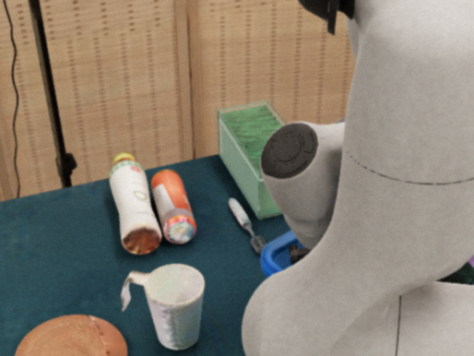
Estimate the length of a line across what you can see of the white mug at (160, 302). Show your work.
Real span ≈ 9.6 cm
Edge pixels: (157, 334), (165, 265)
Span in pixels = √((165 − 157)² + (334 − 265)²) = 69 px
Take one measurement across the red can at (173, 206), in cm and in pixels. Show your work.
Real span ≈ 5.1 cm
Edge pixels: (157, 211), (188, 202)
Span in pixels = √((188 − 157)² + (211 − 202)²) = 32 px
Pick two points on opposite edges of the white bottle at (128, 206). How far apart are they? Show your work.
Real span ≈ 5.4 cm
Edge pixels: (117, 209), (150, 202)
Span in pixels = √((150 − 117)² + (209 − 202)²) = 34 px
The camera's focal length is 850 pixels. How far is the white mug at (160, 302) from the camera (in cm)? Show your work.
Distance from the camera = focal length × real span ÷ span in pixels = 850 × 9.6 ÷ 69 = 118.3 cm
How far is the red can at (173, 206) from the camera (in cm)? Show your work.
Distance from the camera = focal length × real span ÷ span in pixels = 850 × 5.1 ÷ 32 = 135.5 cm
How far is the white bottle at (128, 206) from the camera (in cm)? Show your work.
Distance from the camera = focal length × real span ÷ span in pixels = 850 × 5.4 ÷ 34 = 135.0 cm
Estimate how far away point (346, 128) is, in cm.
60.5
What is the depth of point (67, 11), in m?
1.844
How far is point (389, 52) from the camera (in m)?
0.543
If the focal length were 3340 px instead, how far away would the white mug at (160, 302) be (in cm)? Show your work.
Distance from the camera = focal length × real span ÷ span in pixels = 3340 × 9.6 ÷ 69 = 464.7 cm
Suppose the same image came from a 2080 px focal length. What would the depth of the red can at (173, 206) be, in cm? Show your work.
Distance from the camera = focal length × real span ÷ span in pixels = 2080 × 5.1 ÷ 32 = 331.5 cm
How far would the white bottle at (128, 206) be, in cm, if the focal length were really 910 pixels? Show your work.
Distance from the camera = focal length × real span ÷ span in pixels = 910 × 5.4 ÷ 34 = 144.5 cm
